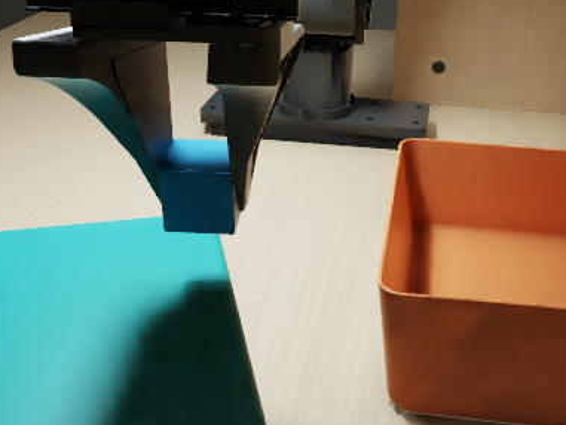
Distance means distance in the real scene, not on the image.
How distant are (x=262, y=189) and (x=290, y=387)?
0.227 metres

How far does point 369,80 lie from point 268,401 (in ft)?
1.690

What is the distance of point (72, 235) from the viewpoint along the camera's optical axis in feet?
1.288

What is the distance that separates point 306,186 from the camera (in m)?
0.600

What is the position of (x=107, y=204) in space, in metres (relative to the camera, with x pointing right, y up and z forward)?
(-0.127, 0.006, 0.575)

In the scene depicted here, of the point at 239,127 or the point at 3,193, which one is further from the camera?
the point at 3,193

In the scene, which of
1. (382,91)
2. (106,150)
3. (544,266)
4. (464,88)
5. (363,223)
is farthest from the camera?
(382,91)

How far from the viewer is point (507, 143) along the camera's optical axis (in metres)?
0.677

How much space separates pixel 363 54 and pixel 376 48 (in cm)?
3.3

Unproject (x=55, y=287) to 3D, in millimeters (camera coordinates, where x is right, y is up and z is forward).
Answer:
(-100, -33, 351)

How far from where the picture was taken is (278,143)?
0.677 m

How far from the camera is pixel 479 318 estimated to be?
0.343 meters

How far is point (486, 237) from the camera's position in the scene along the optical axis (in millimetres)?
520

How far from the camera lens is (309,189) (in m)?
0.596

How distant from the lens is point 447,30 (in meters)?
0.730

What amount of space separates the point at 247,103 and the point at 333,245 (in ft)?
0.886

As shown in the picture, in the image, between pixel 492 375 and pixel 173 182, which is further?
pixel 492 375
